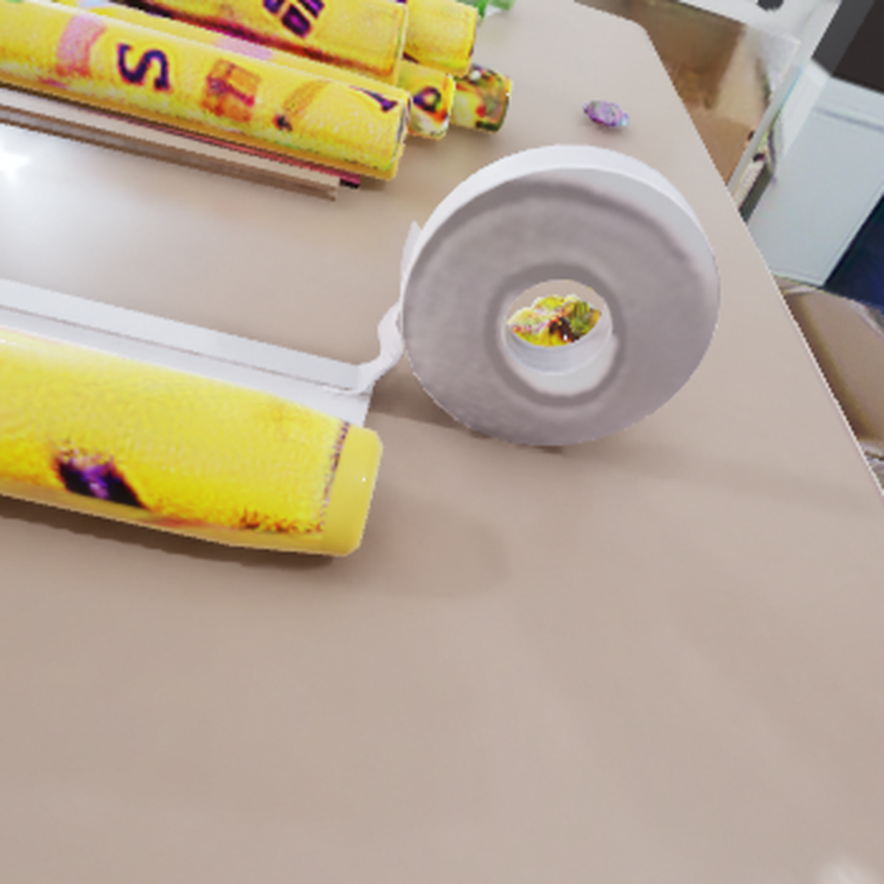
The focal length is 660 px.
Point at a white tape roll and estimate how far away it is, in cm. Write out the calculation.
Location: (598, 394)
Edges: (403, 252), (712, 338)
Apparent size = sqrt((712 - 403)**2 + (338 - 252)**2) = 321 px
Actual size ~ 7.2 cm
Depth = focal length * actual size / apparent size = 660 * 7.2 / 321 = 14.8 cm
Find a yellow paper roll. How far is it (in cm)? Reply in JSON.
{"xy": [175, 406], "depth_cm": 11.5}
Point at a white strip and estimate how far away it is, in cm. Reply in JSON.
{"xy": [197, 338], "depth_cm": 16.5}
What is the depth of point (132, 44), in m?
0.227
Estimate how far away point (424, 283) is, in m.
0.141
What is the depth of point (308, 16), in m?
0.256
